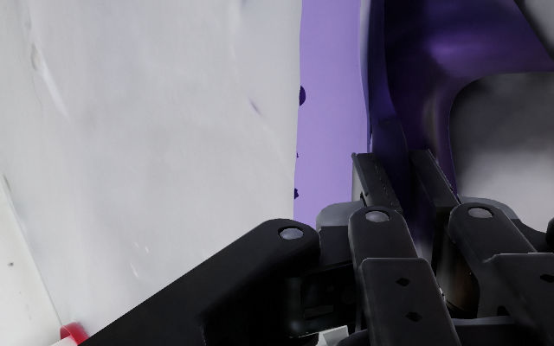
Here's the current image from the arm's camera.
the spot at <139, 3> depth value	0.368 m
the spot at <344, 64> or the spot at <125, 213> farther away	The spot at <125, 213>
spatial distance the spot at <213, 316> to the spot at <499, 28>	0.115 m
depth of the spot at <499, 28>	0.166 m
the spot at <213, 316> camera distance	0.100 m
